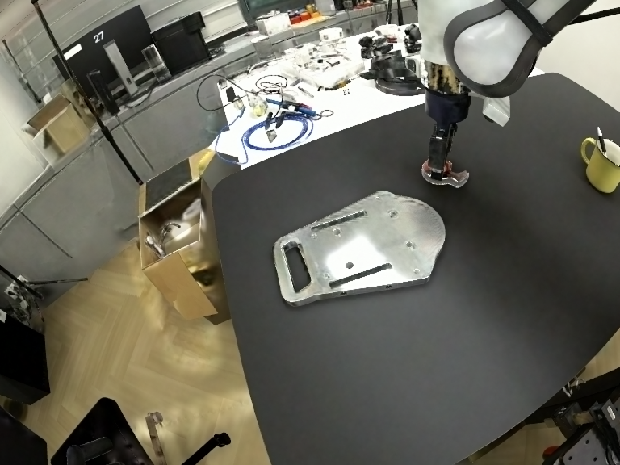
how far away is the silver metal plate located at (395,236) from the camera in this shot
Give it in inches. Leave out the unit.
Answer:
18.1
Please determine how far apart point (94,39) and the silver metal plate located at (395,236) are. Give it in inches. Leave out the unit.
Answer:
71.6
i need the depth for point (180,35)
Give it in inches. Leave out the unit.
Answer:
47.2
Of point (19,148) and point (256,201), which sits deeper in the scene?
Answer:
point (19,148)
